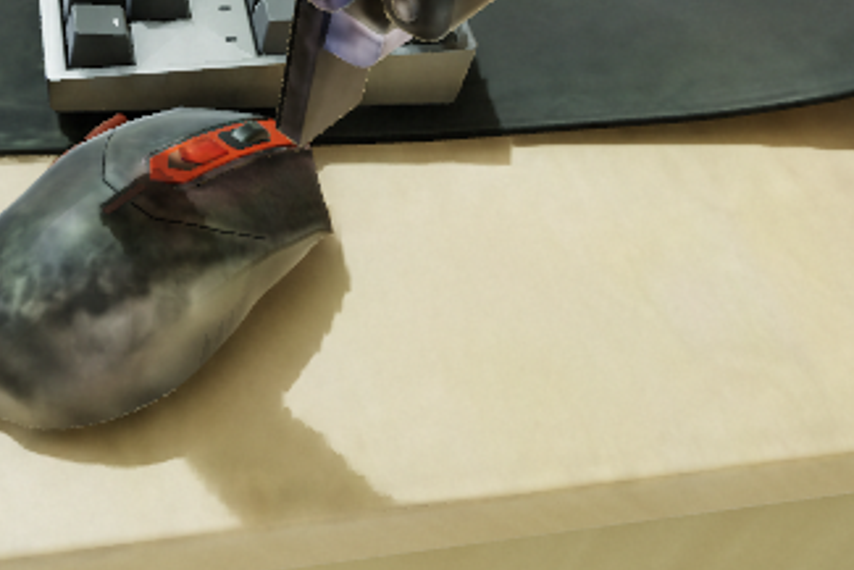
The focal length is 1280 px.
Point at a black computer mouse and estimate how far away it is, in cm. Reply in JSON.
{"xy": [237, 200], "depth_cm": 33.9}
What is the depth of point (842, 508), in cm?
43.6
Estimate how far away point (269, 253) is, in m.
0.34
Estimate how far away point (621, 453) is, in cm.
34.6
